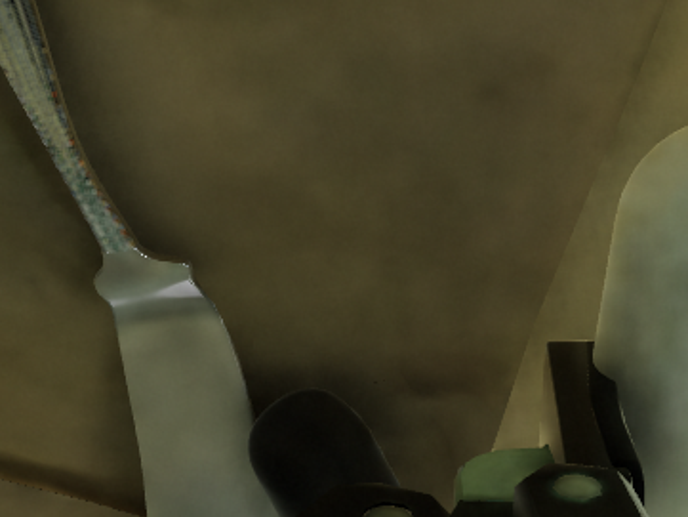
From the viewpoint of this photo, pixel (130, 254) is 19 centimetres away.
Comparing how far pixel (187, 296) and pixel (528, 75) are from the camera, the nearer is pixel (528, 75).
In this image, the depth of pixel (565, 268) is roughly 19 centimetres.
Along the camera's viewing axis, pixel (445, 422) is 21 centimetres out.
For pixel (279, 260) versus pixel (631, 285), the deeper object is pixel (279, 260).
Straight-line distance, pixel (565, 268) to pixel (631, 285): 5 centimetres.
